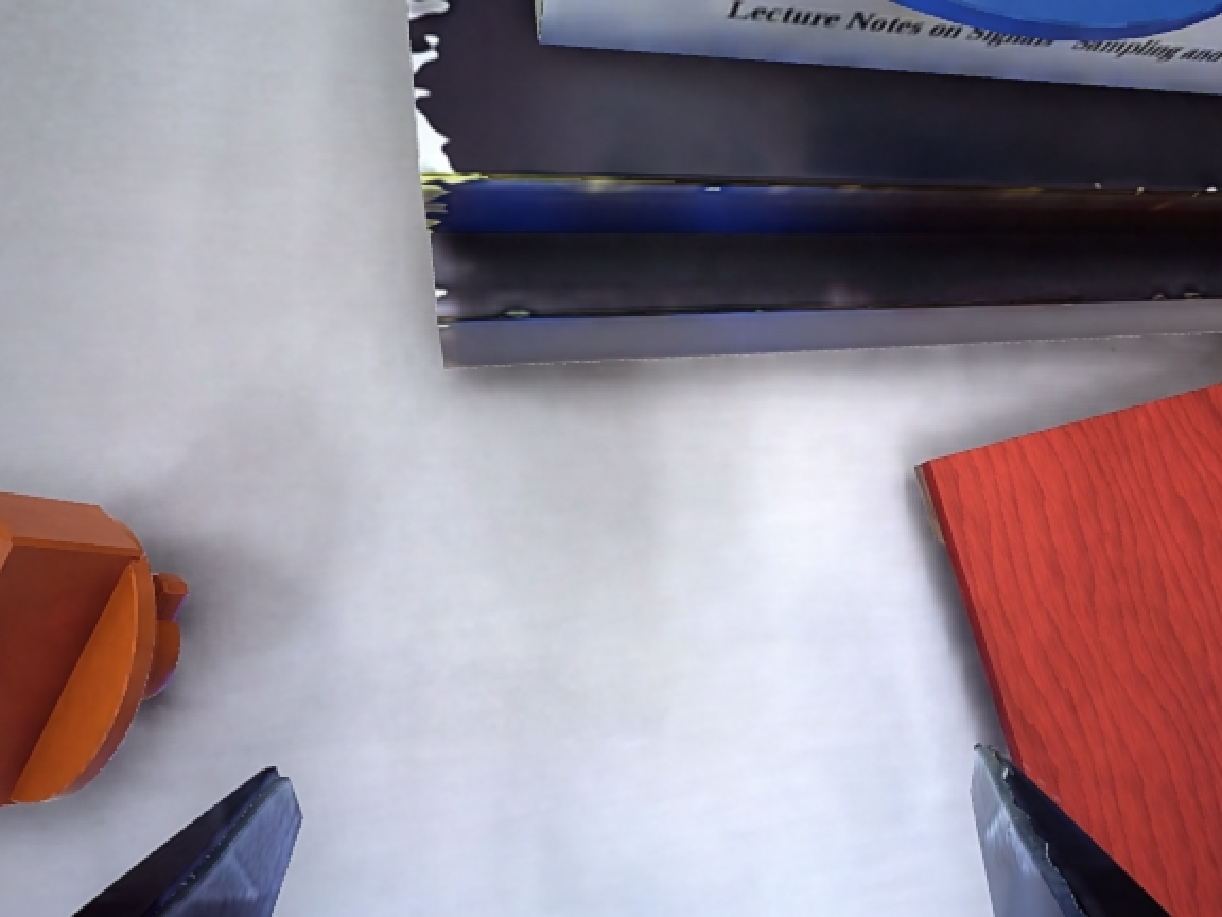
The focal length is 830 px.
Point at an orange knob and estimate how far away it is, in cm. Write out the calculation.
Position in the image: (26, 718)
Opposite edges: (51, 499), (51, 800)
Size in pixels = 800 - 499 = 301 px
Actual size ≈ 4.2 cm
Distance from the camera = focal length · actual size / size in pixels = 830 · 4.2 / 301 = 11.6 cm
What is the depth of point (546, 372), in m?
0.169
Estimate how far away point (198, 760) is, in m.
0.140
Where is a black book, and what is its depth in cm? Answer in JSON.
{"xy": [592, 115], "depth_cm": 12.8}
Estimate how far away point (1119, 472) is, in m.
0.192
